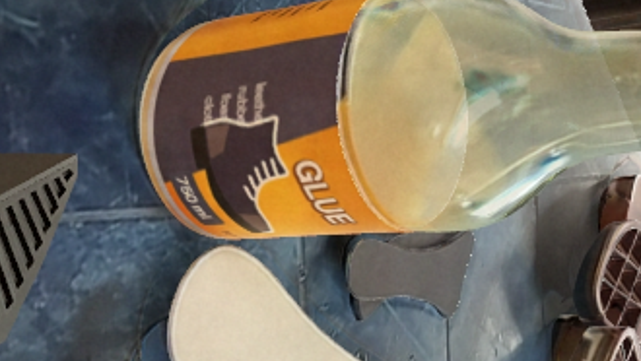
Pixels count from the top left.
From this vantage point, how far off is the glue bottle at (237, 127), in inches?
Somewhere near 13.1 inches.
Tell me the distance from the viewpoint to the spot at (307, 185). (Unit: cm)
Around 32.6 centimeters.
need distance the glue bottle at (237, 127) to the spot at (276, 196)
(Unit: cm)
That's roughly 2.9 centimeters.
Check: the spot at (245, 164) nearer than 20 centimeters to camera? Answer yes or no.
no
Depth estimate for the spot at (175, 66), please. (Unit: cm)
Close to 35.9 centimeters.
